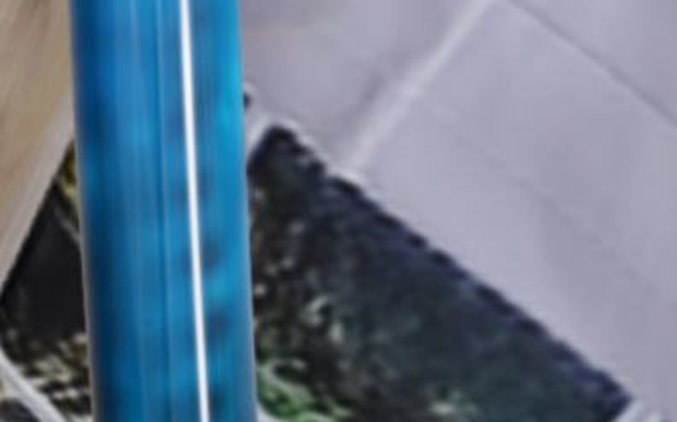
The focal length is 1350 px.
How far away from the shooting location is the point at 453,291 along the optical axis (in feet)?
1.876

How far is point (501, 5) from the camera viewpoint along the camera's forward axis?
524 mm

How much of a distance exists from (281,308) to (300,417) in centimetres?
5.3

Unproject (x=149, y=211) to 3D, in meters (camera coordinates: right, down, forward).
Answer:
(-0.016, 0.000, 0.112)

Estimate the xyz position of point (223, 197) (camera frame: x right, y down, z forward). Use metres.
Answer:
(-0.010, -0.001, 0.114)

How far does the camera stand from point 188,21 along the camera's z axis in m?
0.110

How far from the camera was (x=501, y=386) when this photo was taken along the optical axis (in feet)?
1.900

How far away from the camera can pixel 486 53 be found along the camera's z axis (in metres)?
0.532

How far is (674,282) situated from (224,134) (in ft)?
1.441

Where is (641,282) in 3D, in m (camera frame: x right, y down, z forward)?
(0.118, 0.028, 0.536)

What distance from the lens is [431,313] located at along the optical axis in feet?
1.899

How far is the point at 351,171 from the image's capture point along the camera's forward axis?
0.571 metres

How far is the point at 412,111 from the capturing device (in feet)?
1.809

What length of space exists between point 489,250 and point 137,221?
17.89 inches

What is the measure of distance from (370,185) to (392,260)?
0.034 m

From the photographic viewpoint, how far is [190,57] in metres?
0.110

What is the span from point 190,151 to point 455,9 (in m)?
0.430
